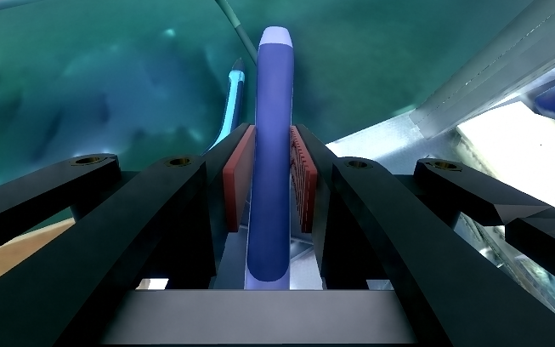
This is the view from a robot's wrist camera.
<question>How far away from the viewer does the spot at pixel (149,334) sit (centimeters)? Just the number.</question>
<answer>1.9</answer>
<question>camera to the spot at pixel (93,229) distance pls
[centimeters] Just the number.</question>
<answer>2.5</answer>
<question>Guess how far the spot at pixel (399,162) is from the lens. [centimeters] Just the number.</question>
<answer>23.8</answer>
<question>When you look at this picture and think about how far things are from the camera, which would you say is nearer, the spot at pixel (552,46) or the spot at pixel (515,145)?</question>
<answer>spot at pixel (552,46)</answer>
